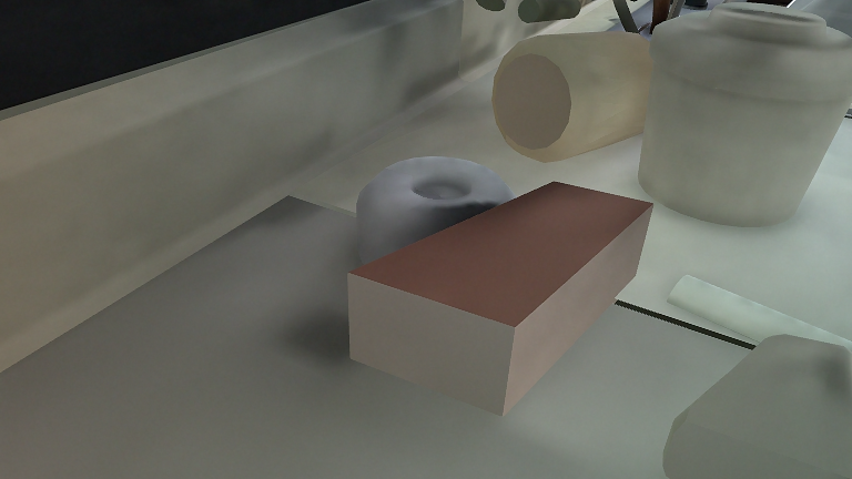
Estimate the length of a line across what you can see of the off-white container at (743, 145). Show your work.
Actual size ≈ 10.5 cm
Edges: (736, 227), (756, 3)
Size in the image = √((756 − 736)² + (227 − 3)²) = 225 px
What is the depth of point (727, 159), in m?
0.30
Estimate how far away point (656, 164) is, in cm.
33.1
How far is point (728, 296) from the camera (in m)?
0.26
